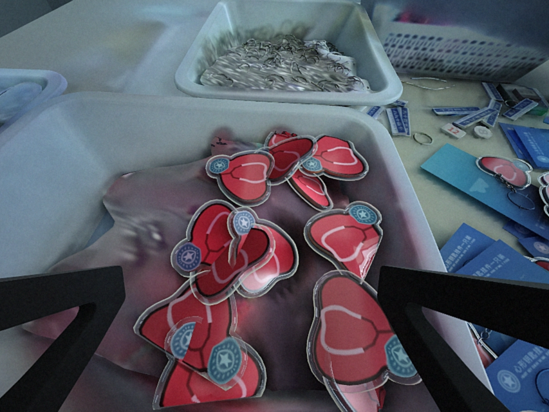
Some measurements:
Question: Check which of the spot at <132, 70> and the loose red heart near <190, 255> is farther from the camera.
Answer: the spot at <132, 70>

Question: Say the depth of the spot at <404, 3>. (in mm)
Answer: roughly 343 mm

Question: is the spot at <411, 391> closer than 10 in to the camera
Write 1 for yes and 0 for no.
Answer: 1

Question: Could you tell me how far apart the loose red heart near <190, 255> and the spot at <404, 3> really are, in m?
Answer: roughly 0.467 m

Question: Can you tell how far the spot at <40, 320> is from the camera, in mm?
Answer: roughly 138 mm

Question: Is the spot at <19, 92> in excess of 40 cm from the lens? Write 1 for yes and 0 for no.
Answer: 0

